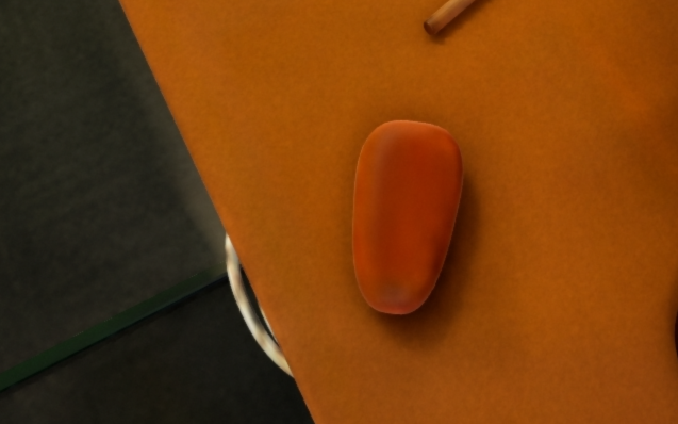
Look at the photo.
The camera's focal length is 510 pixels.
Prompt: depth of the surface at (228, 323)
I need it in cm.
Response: 80.3 centimetres

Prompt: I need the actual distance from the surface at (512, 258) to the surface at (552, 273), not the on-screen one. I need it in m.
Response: 0.020 metres

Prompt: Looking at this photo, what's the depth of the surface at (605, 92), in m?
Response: 0.247 metres

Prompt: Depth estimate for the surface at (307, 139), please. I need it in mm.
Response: 259 millimetres

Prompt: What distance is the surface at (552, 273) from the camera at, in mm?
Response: 225 millimetres

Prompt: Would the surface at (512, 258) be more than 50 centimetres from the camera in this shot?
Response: no

